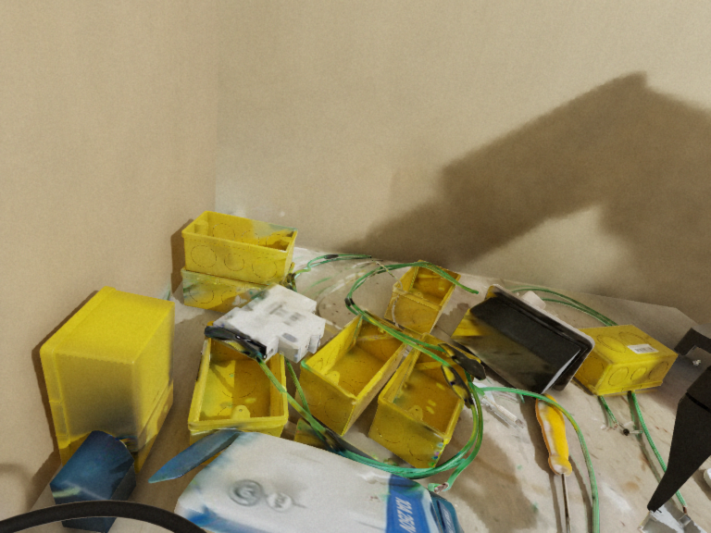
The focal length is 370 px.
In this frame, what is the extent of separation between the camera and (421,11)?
424mm

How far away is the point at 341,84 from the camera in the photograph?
1.502 feet

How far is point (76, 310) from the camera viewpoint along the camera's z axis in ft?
0.735

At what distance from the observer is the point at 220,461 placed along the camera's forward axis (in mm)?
190

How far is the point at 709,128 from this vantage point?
1.636 feet

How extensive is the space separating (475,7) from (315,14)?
0.185 m

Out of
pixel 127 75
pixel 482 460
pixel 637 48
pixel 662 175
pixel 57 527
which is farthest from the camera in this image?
pixel 662 175

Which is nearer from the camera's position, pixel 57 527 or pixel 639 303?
pixel 57 527

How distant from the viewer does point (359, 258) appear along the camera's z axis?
0.559 m

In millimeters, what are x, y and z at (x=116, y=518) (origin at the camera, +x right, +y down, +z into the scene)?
(-138, 146, 212)

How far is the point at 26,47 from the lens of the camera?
159mm

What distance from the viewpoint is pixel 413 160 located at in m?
0.506

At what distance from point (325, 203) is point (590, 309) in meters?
0.432

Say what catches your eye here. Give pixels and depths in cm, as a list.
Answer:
- screwdriver (554, 431): 31.7 cm
- yellow wall box (325, 393): 28.3 cm
- black wall box (546, 340): 35.5 cm
- circuit breaker (264, 327): 29.2 cm

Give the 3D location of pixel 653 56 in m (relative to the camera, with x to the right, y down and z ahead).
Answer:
(0.369, -0.260, 0.455)

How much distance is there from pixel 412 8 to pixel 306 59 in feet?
0.442

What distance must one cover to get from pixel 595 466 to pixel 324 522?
0.267 metres
